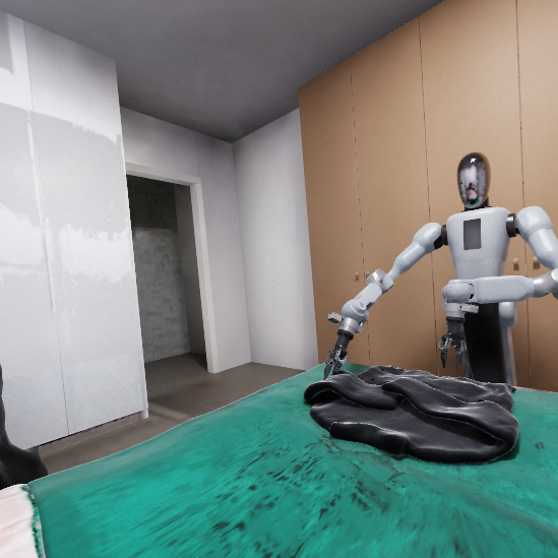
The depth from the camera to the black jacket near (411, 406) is 93cm.
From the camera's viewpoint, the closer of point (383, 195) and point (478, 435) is point (478, 435).
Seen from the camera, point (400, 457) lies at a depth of 71cm.
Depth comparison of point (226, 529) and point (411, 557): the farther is point (226, 529).
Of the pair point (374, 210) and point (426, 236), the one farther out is point (374, 210).
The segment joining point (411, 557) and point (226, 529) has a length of 32cm.
